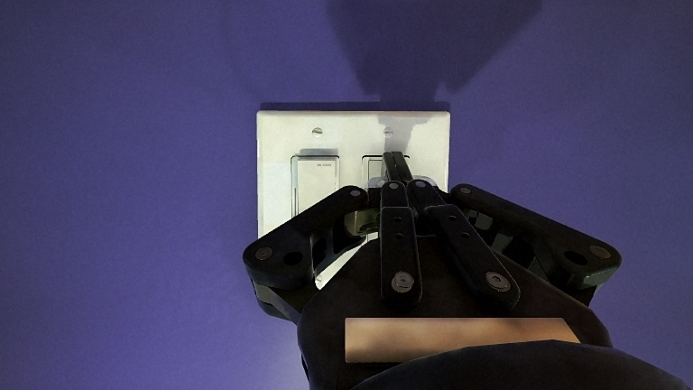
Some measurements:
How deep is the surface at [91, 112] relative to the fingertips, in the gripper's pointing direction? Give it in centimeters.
~2.6 centimeters
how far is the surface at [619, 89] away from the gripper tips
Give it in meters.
~0.167 meters
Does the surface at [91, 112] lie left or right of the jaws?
left
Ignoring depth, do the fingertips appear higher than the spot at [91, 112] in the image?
no
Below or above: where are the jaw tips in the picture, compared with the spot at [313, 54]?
below
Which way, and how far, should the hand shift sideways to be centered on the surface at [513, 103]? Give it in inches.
3.4 inches right
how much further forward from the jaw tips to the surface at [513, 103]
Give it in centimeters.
~3.3 centimeters
